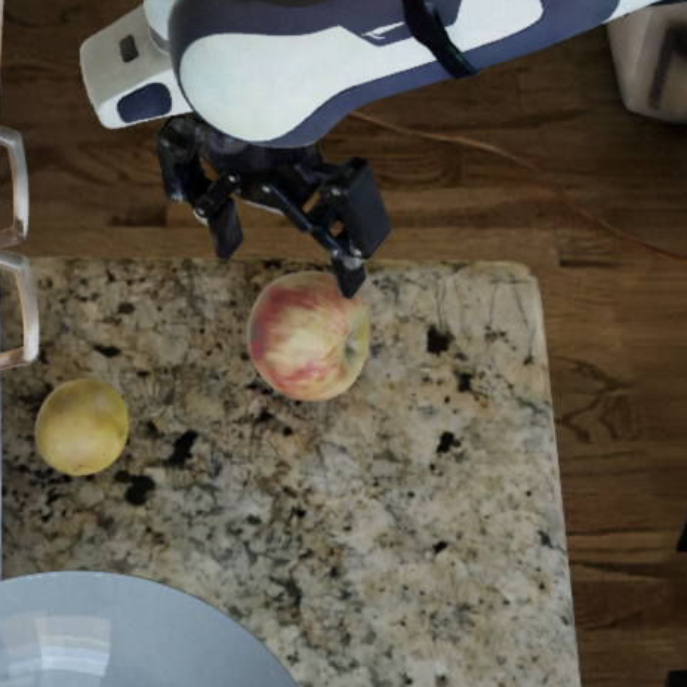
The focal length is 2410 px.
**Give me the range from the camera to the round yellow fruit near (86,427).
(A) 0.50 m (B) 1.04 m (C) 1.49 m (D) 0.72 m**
C

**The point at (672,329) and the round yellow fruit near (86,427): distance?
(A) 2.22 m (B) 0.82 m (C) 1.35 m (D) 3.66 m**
C

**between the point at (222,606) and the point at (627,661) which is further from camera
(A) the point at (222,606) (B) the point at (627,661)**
B

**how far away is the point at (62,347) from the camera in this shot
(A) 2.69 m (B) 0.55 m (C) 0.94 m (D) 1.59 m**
D

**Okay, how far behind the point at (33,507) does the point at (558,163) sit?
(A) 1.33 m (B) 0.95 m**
A

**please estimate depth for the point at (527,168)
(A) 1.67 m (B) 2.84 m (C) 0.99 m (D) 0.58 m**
B

